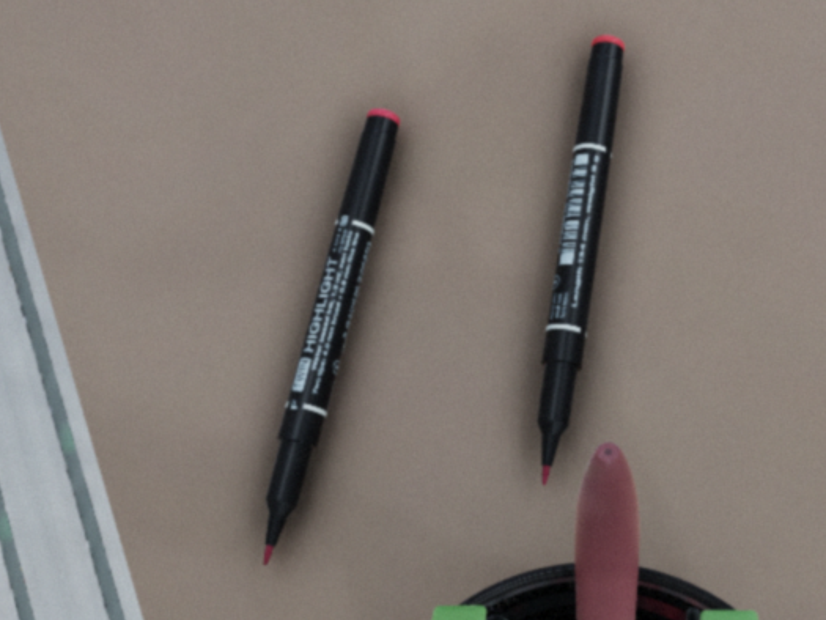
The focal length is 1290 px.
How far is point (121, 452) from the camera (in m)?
0.337
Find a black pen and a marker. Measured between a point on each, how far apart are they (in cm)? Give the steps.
Black pen: at (313, 354), depth: about 33.1 cm
Marker: at (584, 166), depth: about 34.3 cm
Gap across the image: about 8.6 cm
Depth gap = 34.3 - 33.1 = 1.2 cm
Distance = sqrt(gap across the image^2 + depth gap^2) = sqrt(8.6^2 + 1.2^2) = 8.7 cm
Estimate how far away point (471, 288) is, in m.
0.346
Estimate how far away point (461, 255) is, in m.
0.349
